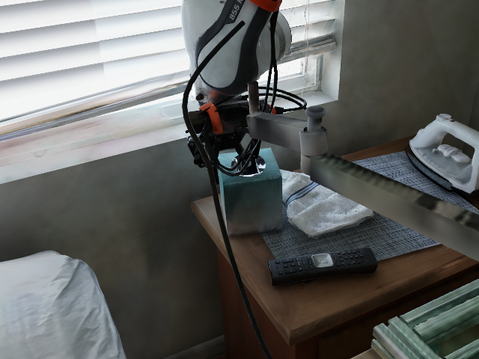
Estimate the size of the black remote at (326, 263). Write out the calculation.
Real size ≈ 19.0 cm
Endpoints: (268, 273), (374, 256)
Size in the image = √((374 − 268)² + (273 − 256)²) = 107 px
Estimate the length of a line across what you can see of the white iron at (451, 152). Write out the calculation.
Real size ≈ 13.9 cm
Endpoints: (434, 183), (467, 126)
Size in the image = √((467 − 434)² + (183 − 126)²) = 66 px
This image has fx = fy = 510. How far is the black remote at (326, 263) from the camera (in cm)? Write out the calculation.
Distance = focal length × real size ÷ size in the image = 510 × 19.0 ÷ 107 = 90.6 cm
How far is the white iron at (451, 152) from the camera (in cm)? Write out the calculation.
Distance = focal length × real size ÷ size in the image = 510 × 13.9 ÷ 66 = 107.4 cm
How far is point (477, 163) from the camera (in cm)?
103.5
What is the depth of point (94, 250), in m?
1.167
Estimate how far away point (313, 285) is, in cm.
88.0
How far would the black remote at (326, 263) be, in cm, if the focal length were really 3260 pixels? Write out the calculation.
Distance = focal length × real size ÷ size in the image = 3260 × 19.0 ÷ 107 = 578.9 cm
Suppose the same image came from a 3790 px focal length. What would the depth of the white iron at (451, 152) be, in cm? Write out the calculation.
Distance = focal length × real size ÷ size in the image = 3790 × 13.9 ÷ 66 = 798.2 cm
